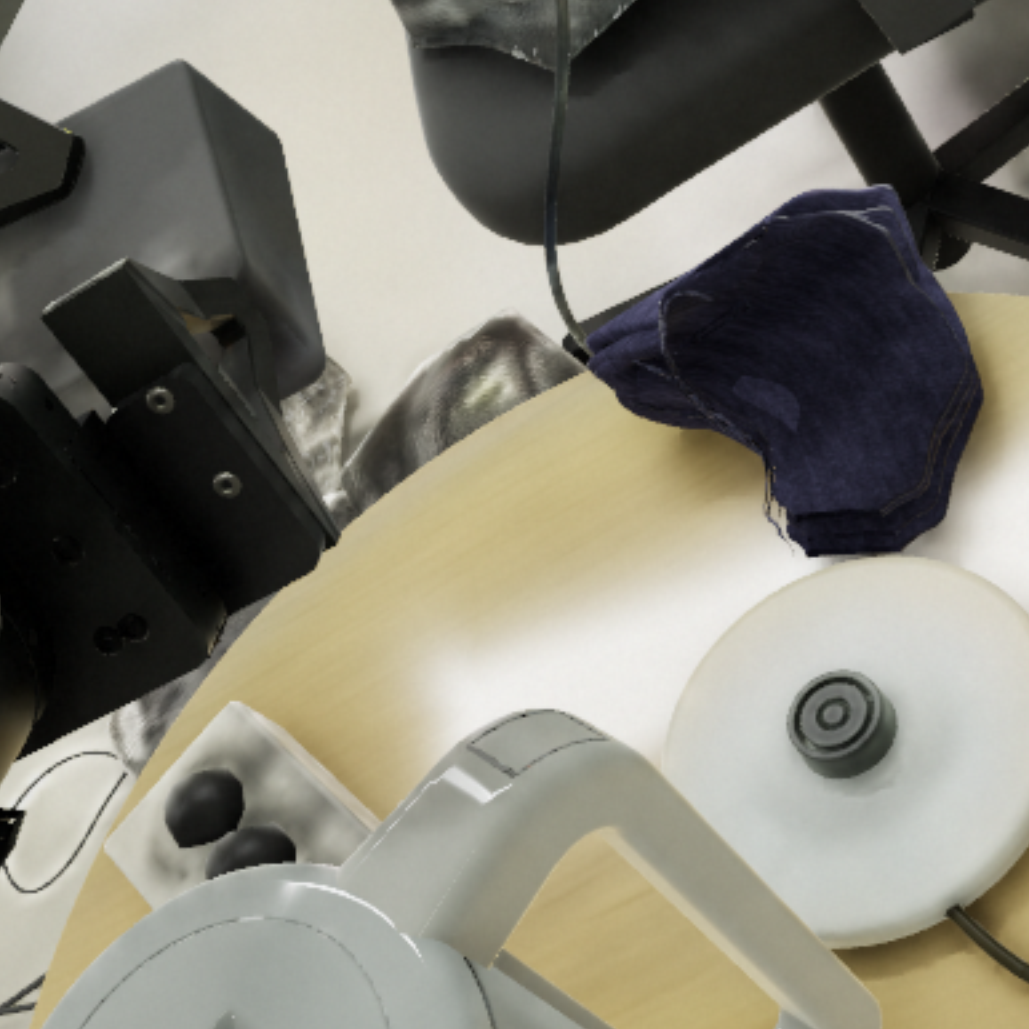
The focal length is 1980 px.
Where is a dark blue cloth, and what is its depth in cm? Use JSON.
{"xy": [851, 401], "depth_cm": 74.5}
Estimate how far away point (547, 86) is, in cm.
130.4
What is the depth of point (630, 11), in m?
1.294
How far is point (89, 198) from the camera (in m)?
0.468
